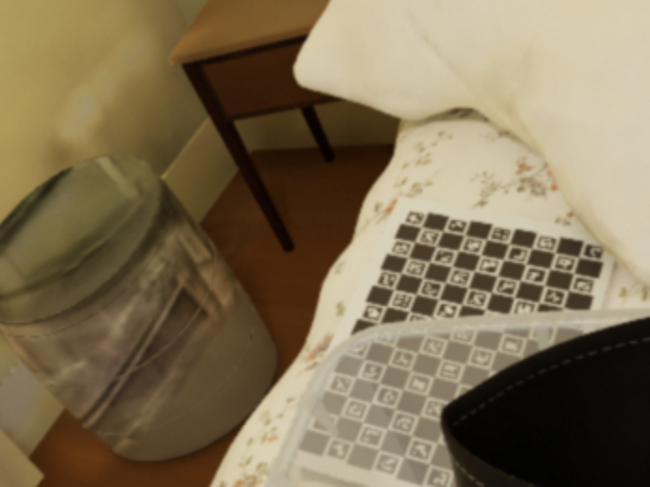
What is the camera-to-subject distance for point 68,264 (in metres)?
2.054

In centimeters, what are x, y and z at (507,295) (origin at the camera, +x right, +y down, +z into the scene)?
(15.1, 4.6, 81.1)

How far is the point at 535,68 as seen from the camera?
88.7 cm

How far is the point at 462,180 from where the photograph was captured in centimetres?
100.9

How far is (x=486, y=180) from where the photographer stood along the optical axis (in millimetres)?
993

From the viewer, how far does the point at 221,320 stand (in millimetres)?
1819

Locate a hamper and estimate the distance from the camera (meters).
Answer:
(66, 297), 2.066 meters

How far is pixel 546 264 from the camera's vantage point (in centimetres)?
83.2

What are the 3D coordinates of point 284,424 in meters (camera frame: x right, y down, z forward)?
(-0.036, 0.157, 0.800)

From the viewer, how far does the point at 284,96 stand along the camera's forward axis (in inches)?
79.18

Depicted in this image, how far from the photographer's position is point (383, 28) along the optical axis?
42.54 inches
